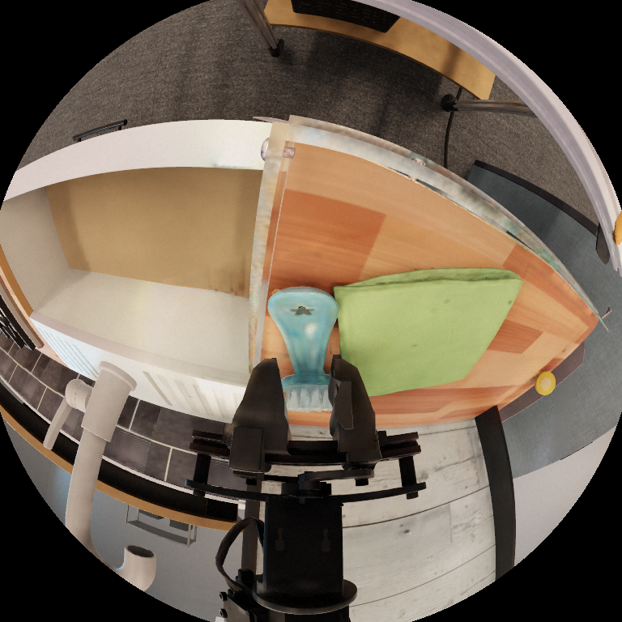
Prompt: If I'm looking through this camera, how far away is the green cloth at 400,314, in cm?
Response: 9.6

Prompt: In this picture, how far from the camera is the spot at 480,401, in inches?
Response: 8.3

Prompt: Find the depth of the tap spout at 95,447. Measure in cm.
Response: 10.9

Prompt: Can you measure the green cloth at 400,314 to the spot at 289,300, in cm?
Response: 5.1

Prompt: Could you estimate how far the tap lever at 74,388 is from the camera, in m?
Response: 0.128

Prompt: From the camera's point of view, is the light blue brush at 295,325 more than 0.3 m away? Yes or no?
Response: no

